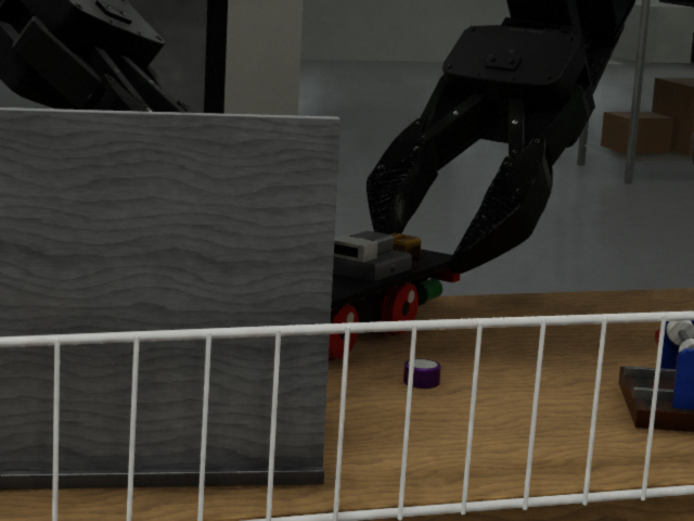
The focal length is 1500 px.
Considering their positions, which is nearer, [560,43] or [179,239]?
[179,239]

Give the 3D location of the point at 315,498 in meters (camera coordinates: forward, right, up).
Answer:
(0.590, -0.013, -0.094)

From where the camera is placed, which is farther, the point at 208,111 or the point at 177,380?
the point at 208,111

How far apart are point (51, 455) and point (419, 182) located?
37.2 centimetres

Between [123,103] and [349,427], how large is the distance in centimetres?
18.4

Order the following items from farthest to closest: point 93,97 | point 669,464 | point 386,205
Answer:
point 386,205 > point 93,97 > point 669,464

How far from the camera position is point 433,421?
2.246 ft

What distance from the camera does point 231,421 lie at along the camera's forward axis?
0.593m

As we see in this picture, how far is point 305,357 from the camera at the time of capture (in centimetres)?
59.2

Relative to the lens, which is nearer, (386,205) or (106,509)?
(106,509)

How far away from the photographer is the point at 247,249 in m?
0.577

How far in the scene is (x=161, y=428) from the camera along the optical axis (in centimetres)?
58.9

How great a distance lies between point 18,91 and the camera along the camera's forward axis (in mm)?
739

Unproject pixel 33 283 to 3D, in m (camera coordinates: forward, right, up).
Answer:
(0.567, -0.119, -0.009)

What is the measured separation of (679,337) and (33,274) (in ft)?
1.054

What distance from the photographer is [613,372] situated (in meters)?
0.772

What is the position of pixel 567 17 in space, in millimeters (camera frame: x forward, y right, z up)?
(922, 136, 149)

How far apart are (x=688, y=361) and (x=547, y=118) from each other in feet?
0.827

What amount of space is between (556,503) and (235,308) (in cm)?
15.1

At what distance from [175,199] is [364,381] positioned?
0.202m

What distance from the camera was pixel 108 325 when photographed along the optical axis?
575mm

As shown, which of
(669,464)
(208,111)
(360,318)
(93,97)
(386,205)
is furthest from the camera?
(208,111)

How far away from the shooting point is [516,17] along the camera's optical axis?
3.096ft
